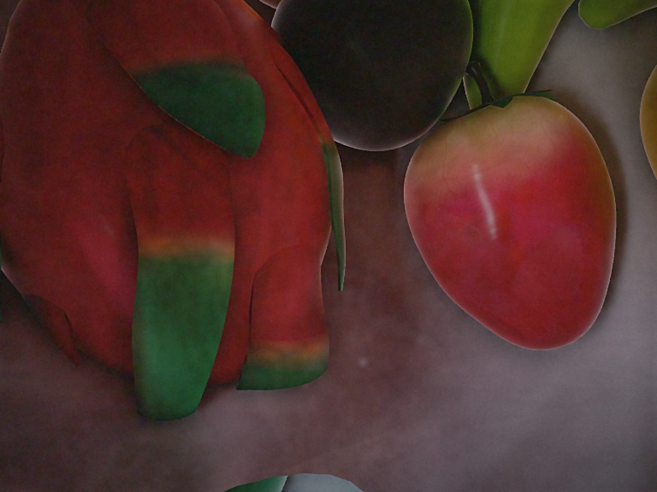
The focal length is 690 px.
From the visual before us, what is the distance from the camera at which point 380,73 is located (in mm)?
187

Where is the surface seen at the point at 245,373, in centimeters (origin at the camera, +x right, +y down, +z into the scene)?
(-2.1, 3.2, 17.4)

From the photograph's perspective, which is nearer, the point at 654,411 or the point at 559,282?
the point at 559,282

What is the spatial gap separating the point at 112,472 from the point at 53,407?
0.067 ft

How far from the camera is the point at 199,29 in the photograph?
0.155 metres

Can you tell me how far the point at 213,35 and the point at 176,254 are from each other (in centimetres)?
5.1

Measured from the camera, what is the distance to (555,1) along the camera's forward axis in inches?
8.44

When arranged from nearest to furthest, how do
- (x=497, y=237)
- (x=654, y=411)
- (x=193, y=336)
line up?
1. (x=193, y=336)
2. (x=497, y=237)
3. (x=654, y=411)

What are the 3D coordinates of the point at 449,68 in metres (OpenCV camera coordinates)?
(0.034, -0.050, 0.197)

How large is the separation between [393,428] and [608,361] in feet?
0.243

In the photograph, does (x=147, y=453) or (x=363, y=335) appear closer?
(x=147, y=453)

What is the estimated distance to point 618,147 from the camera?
23.6 centimetres

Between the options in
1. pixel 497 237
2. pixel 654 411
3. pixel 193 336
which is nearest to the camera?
pixel 193 336

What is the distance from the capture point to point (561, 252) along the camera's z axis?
0.184 metres

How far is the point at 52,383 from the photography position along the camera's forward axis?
16.1cm

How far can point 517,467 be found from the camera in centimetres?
20.7

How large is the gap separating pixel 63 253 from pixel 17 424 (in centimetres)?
3.9

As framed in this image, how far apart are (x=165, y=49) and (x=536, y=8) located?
122 mm

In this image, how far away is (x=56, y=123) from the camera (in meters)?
0.150

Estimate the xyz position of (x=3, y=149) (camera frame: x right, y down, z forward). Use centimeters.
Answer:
(-7.3, -2.2, 15.7)

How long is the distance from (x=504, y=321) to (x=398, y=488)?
55 mm

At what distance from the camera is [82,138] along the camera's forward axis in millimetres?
148

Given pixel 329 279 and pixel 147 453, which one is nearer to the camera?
pixel 147 453
